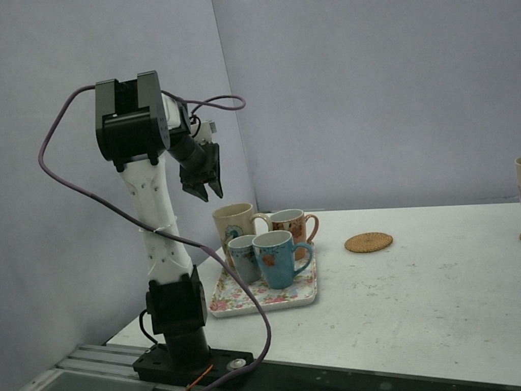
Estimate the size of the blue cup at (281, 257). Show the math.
True size: about 11.0 cm
Edges: (259, 266), (310, 246)
Size in the image = sqrt((310 - 259)^2 + (266 - 246)^2) = 55 px
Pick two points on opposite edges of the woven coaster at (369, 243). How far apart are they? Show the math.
True size: about 11.0 cm
Edges: (344, 245), (393, 240)
Size in the image = sqrt((393 - 344)^2 + (245 - 240)^2) = 49 px
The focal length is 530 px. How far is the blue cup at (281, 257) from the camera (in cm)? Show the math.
Distance from the camera = focal length * true size / size in the image = 530 * 11.0 / 55 = 106.0 cm
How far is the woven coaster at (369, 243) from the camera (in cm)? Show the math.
Distance from the camera = focal length * true size / size in the image = 530 * 11.0 / 49 = 119.0 cm
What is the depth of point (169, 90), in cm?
132.3
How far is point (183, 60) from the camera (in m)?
1.381
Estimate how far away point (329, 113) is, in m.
1.462
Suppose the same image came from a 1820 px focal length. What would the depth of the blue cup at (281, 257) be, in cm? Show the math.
Distance from the camera = focal length * true size / size in the image = 1820 * 11.0 / 55 = 364.0 cm
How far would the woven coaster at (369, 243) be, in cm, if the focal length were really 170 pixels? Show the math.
Distance from the camera = focal length * true size / size in the image = 170 * 11.0 / 49 = 38.2 cm
